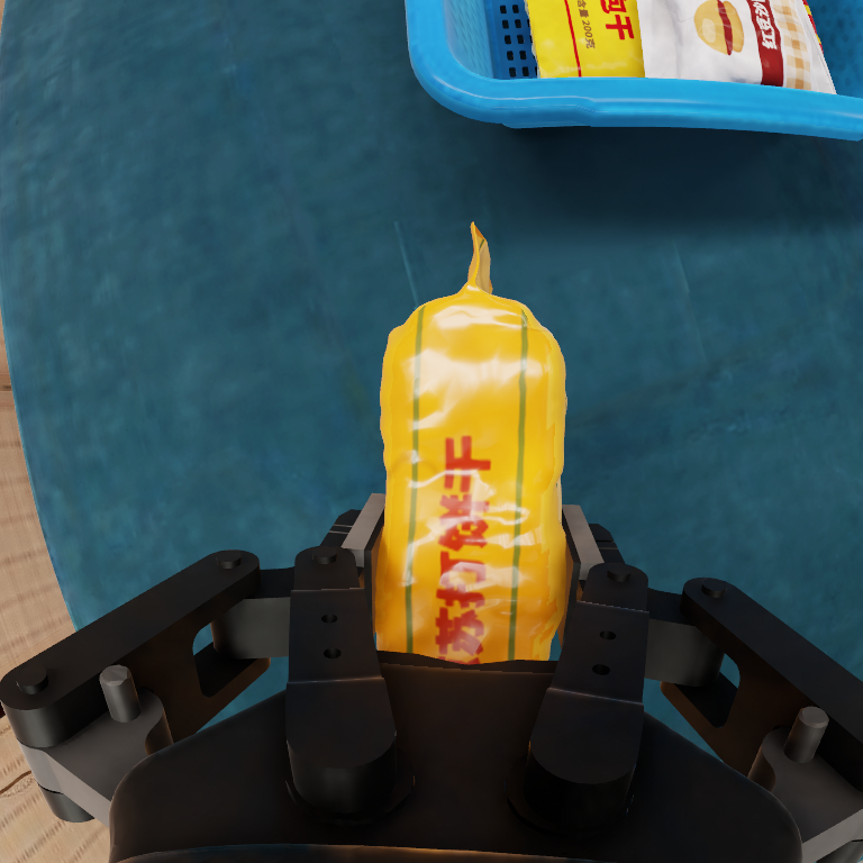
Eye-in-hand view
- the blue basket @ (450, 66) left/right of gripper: left
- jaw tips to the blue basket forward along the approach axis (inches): 4
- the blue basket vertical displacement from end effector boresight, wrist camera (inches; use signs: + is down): -6
